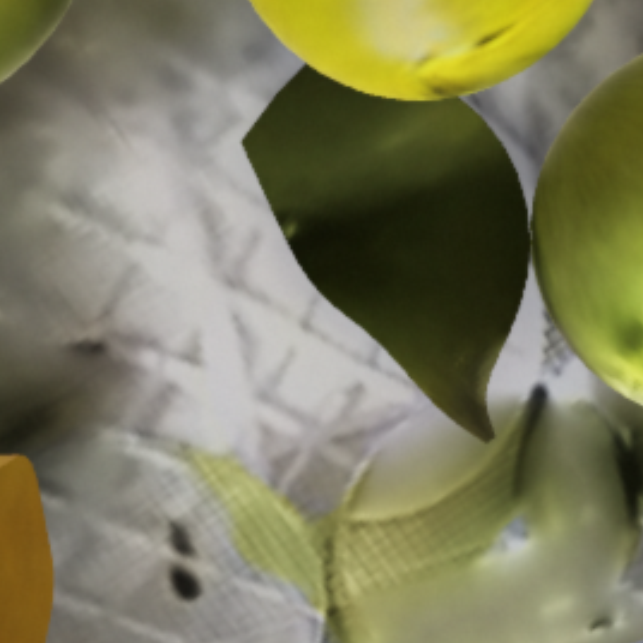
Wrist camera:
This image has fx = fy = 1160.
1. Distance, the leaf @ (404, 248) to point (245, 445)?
4.4 cm
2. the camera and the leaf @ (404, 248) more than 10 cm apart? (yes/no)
yes
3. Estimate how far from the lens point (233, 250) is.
19.5 cm
